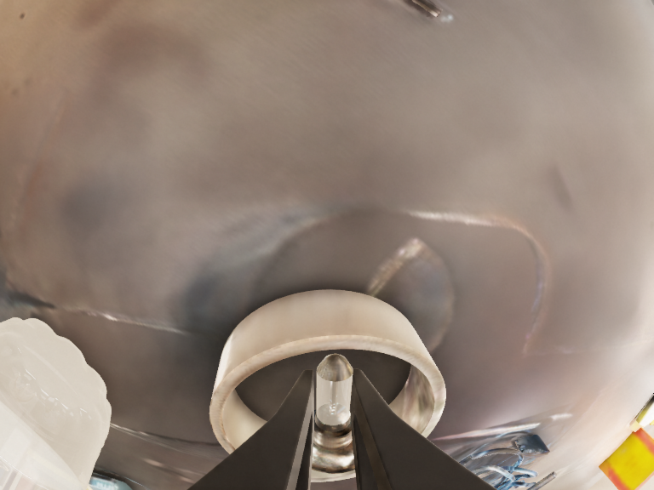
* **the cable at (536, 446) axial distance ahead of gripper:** 20 millimeters
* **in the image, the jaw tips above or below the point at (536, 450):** above
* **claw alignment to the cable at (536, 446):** 157 millimeters right, 119 millimeters down
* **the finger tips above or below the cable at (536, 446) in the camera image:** above
